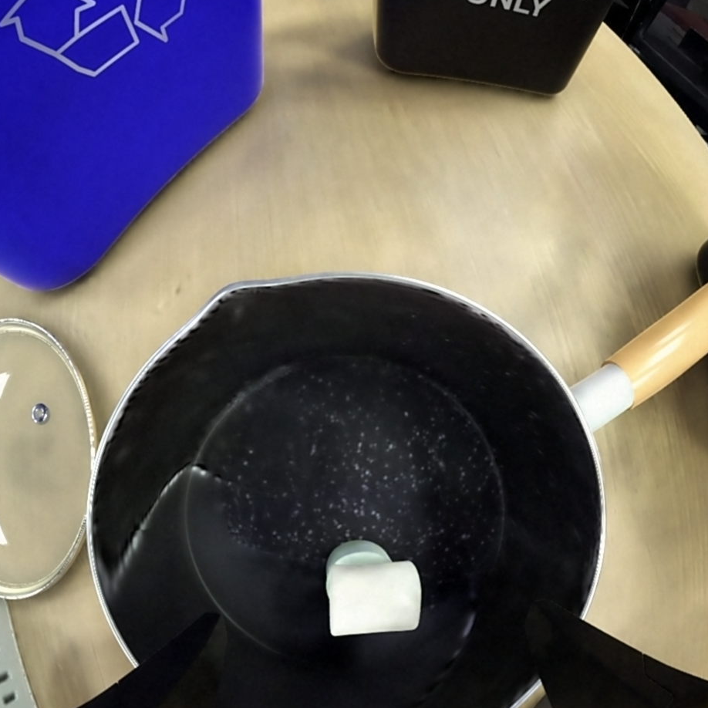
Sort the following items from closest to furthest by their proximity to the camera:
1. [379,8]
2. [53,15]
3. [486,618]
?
[53,15], [486,618], [379,8]

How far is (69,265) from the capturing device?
18.6 cm

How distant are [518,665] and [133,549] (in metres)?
0.143

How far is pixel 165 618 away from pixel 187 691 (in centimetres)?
7.8

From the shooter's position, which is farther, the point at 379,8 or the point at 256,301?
the point at 379,8

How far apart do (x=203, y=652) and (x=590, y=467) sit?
12.2 cm

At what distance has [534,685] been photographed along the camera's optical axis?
9.0 cm

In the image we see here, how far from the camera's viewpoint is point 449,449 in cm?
18.7

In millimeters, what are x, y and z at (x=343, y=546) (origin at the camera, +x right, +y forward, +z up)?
(-4, 165, -84)

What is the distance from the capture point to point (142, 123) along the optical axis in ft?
0.558

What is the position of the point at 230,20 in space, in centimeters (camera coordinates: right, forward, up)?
(-6.7, 16.7, 18.6)

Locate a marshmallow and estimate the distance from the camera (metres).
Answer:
[353,591], 0.120 metres

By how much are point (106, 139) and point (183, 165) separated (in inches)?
2.85

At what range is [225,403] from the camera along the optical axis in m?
0.185

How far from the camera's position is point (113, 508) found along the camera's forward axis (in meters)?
0.114

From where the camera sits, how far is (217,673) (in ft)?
0.238

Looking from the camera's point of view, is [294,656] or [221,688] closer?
[221,688]

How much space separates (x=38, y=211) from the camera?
0.469 feet
